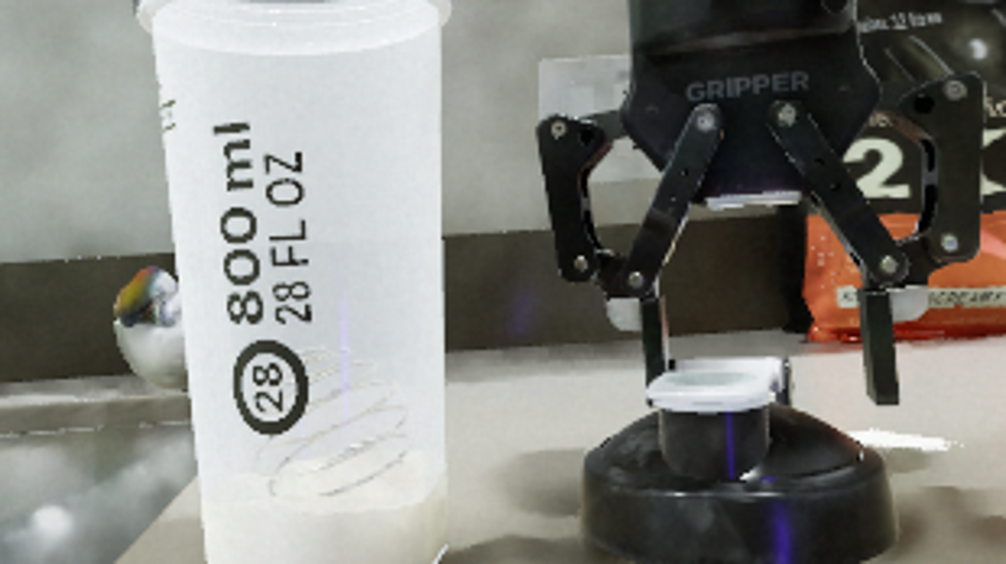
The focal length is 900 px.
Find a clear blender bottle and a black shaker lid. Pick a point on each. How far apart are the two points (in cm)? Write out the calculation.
Clear blender bottle: at (355, 222), depth ≈ 23.9 cm
Black shaker lid: at (715, 432), depth ≈ 25.4 cm
Difference in the image plane ≈ 11.6 cm
Depth difference = 25.4 - 23.9 = 1.5 cm
Total distance = √(difference in the image plane² + depth difference²) = √(11.6² + 1.5²) = 11.7 cm
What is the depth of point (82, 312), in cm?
77.6
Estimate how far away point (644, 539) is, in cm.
25.8
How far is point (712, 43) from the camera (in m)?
0.292
